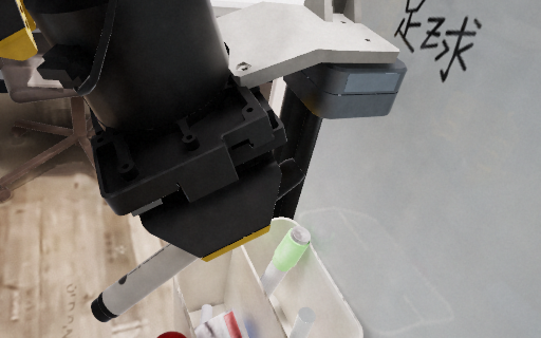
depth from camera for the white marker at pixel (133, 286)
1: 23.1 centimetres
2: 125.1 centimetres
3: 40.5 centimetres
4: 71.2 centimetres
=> 1
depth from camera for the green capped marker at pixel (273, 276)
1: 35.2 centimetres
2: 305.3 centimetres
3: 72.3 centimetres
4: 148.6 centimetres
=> 1
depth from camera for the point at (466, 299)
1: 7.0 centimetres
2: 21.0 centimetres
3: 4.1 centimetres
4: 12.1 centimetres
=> 2
